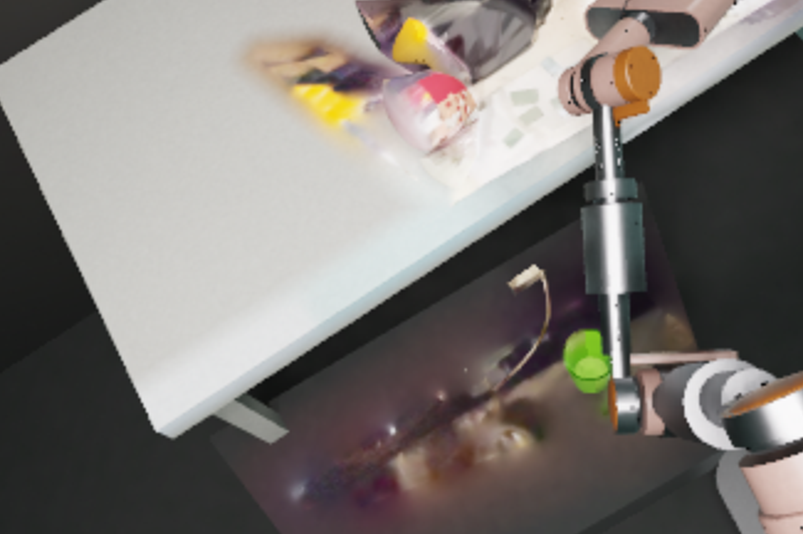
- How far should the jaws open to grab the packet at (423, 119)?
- 10.9 centimeters
